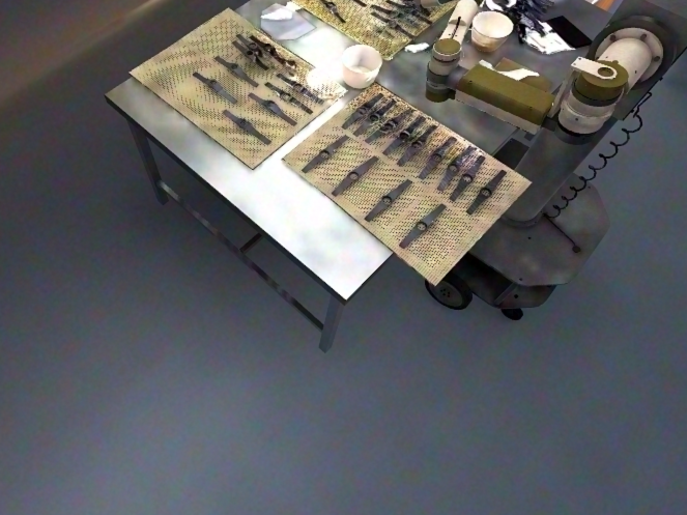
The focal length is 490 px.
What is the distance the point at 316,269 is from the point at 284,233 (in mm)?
152

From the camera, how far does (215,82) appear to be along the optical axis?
5.551ft

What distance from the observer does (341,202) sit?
1.512m

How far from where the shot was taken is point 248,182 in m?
1.515

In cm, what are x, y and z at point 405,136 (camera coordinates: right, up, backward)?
(19.8, 40.3, -166.6)

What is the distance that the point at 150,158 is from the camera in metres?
1.920

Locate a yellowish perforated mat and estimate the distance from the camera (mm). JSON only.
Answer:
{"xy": [355, 29], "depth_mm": 1889}

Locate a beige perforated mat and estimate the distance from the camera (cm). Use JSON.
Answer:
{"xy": [207, 113], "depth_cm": 163.0}

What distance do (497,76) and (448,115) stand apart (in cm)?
52.1

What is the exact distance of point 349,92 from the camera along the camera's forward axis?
174.4 cm

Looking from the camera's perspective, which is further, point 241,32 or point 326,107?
point 241,32

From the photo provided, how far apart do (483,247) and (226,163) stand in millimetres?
970

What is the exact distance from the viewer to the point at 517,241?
188.1cm

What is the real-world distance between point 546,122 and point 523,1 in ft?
3.729

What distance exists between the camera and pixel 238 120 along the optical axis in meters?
1.605

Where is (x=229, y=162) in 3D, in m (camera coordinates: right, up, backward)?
(-0.371, 0.311, -1.545)

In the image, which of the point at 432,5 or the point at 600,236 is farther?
the point at 600,236

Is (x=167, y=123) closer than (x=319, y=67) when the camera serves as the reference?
Yes

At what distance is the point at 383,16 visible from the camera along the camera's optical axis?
193.9 cm
